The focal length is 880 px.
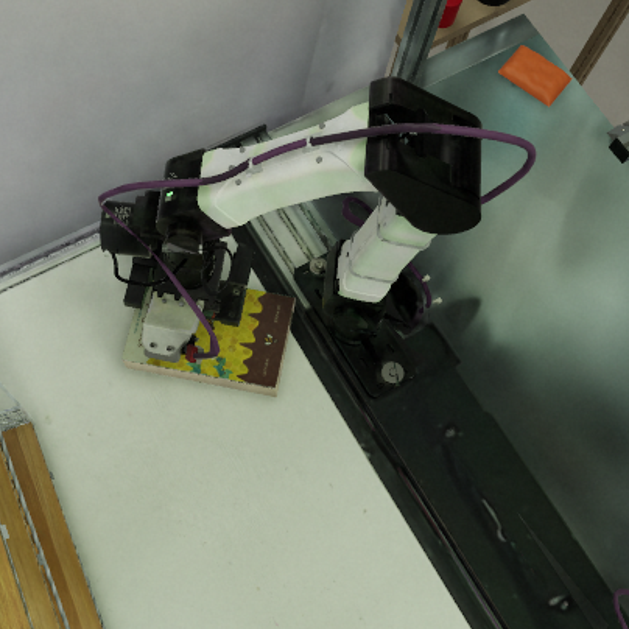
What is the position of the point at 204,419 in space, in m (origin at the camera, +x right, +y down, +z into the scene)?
(-0.135, 0.129, 1.067)

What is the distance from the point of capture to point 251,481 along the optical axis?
104.4cm

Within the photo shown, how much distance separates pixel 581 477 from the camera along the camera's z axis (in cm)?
109.2

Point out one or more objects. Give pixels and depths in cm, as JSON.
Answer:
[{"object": "orange packet", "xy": [533, 80], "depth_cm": 129.7}]

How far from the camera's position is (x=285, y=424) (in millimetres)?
1076

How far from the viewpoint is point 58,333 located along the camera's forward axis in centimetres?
108.7

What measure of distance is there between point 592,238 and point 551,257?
0.219 ft

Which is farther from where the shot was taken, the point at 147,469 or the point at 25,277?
the point at 25,277

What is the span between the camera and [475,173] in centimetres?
77.2

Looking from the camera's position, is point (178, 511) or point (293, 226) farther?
point (293, 226)

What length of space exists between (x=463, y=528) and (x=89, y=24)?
70.0 cm

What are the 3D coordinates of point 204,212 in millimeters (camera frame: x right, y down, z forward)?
(-104, -96, 830)

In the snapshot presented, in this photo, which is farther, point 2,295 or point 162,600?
point 2,295

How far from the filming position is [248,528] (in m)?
1.022

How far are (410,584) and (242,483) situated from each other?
9.10 inches

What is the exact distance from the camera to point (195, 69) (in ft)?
3.422

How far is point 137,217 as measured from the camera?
89.3cm

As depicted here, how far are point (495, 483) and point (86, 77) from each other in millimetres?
669
